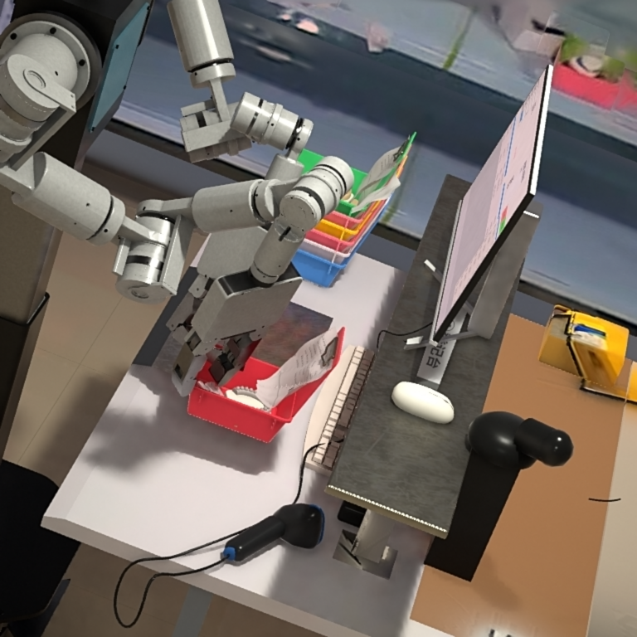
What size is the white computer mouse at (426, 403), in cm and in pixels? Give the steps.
Physical span ≈ 10.5 cm
Opposite edges: (393, 391), (453, 413)
Span in the image = √((453 − 393)² + (413 − 391)²) = 64 px
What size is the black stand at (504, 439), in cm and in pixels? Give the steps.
Physical span ≈ 17.8 cm
Opposite edges: (468, 430), (571, 456)
Span in the image = √((571 − 468)² + (456 − 430)²) = 106 px
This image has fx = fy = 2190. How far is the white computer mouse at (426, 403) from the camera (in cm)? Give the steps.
Depth = focal length × physical span / span in the image = 2190 × 10.5 / 64 = 359.3 cm
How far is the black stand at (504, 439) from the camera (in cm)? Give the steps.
Depth = focal length × physical span / span in the image = 2190 × 17.8 / 106 = 367.8 cm
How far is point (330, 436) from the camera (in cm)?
387.4
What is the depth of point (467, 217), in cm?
392.3
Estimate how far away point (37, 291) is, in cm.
390.0
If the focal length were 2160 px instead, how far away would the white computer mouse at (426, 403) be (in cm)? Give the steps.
Depth = focal length × physical span / span in the image = 2160 × 10.5 / 64 = 354.4 cm
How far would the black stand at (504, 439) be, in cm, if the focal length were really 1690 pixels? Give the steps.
Depth = focal length × physical span / span in the image = 1690 × 17.8 / 106 = 283.8 cm
